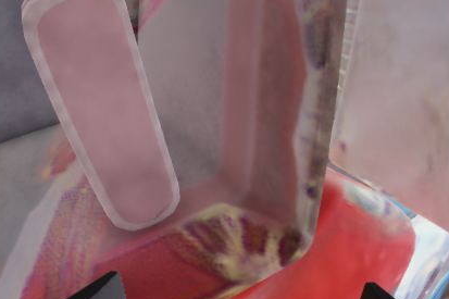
(1) Determine the axial distance between the fingertips and the pink tapered block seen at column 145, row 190. Round it.
Solution: 3 inches
(2) How far ahead of the fingertips is pixel column 204, row 9, measured along the gripper's pointing direction? Round it.
Solution: 6 inches
(3) Sideways adjustment for the pink tapered block? Round it.
Solution: left 2 inches
(4) What lateral offset do the fingertips have to make up to be aligned with pixel column 204, row 9? Round it.
Solution: left 1 inch
(5) Vertical offset of pixel column 204, row 9 w.r.t. gripper axis, gripper frame. Round it.
Solution: up 3 inches
